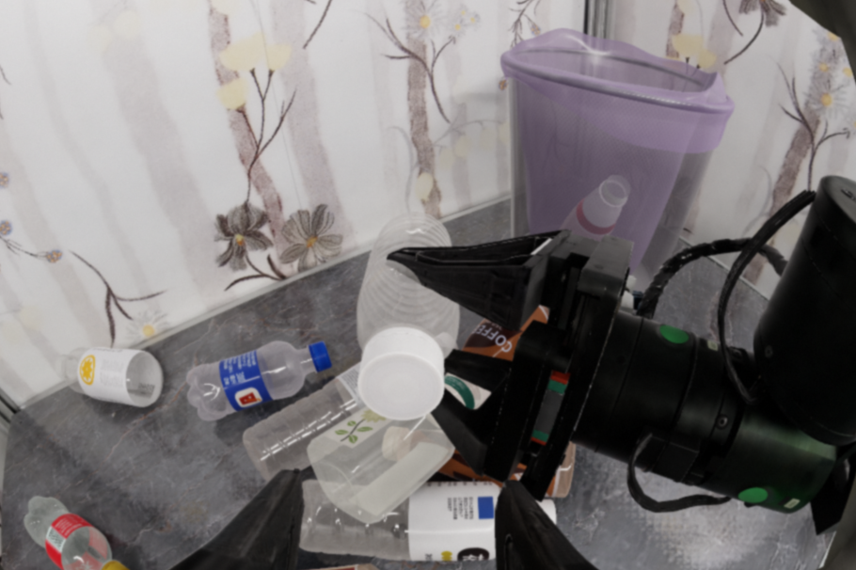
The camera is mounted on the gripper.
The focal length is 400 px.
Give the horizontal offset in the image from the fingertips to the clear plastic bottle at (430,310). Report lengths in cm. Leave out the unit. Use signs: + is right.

1.0

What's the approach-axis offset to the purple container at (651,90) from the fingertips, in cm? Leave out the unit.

24.2

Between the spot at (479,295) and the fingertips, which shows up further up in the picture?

The spot at (479,295)

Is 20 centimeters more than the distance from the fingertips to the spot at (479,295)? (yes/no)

Yes

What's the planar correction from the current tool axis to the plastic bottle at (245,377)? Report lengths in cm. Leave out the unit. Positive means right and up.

-16.3, -13.7

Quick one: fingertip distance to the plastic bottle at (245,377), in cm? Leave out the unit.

31.7

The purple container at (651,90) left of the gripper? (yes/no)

No

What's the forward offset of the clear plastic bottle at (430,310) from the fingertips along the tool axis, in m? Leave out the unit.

0.079

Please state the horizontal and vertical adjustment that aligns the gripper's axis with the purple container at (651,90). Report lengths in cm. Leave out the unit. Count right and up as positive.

19.9, 13.3

